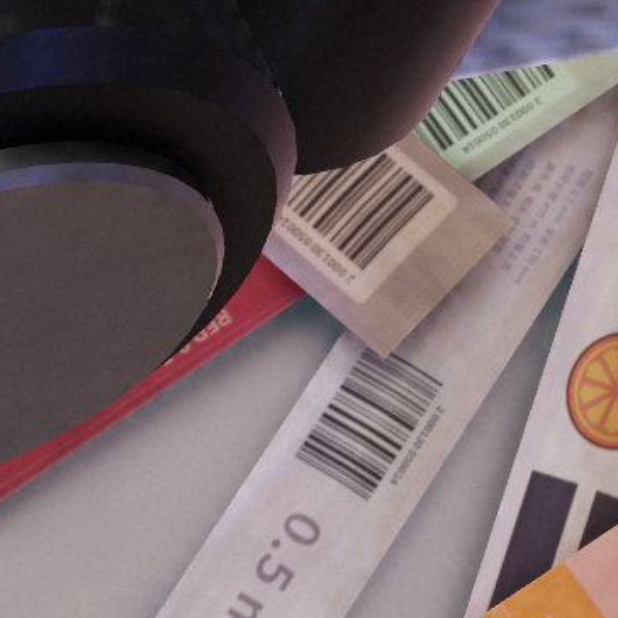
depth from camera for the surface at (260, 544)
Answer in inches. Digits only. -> 21.8
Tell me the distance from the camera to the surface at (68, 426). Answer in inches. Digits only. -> 11.1
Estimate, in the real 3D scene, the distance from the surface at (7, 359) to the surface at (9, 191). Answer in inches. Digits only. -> 1.0
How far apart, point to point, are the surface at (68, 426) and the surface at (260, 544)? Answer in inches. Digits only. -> 10.8
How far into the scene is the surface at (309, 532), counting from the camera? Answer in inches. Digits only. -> 21.8
